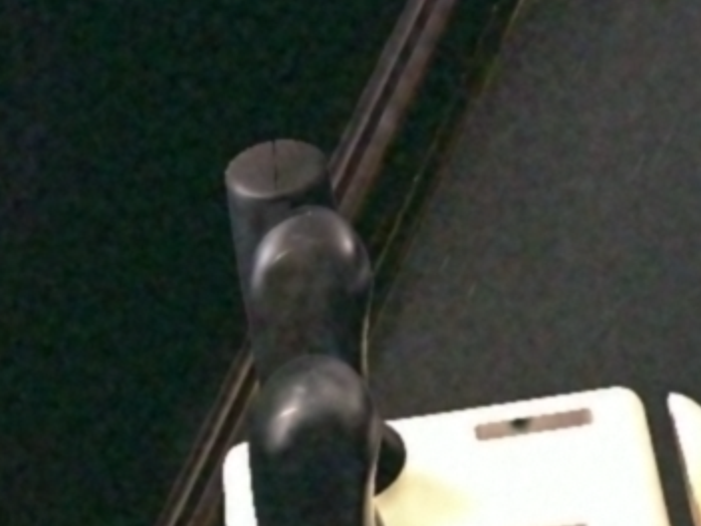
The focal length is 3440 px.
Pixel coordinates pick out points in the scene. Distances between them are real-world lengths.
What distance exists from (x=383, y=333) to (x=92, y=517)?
8.1 cm

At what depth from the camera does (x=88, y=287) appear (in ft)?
2.570

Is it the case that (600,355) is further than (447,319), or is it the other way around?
(447,319)

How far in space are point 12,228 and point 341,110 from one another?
0.381ft

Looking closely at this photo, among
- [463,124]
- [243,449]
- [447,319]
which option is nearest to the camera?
[243,449]

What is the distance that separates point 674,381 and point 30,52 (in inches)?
6.84

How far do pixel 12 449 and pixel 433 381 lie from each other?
9.5 cm

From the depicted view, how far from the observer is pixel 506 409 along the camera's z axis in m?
0.527

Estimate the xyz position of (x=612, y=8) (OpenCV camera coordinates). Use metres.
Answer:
(0.063, -0.061, 0.829)

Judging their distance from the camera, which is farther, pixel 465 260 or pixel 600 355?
pixel 465 260

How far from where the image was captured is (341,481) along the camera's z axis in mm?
451

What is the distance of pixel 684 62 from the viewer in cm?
79.0

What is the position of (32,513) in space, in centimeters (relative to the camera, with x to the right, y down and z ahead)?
(-7.0, 5.5, 76.1)

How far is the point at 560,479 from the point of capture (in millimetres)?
511

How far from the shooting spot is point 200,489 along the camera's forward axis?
0.781 meters

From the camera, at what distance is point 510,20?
0.858 meters

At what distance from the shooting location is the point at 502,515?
506mm
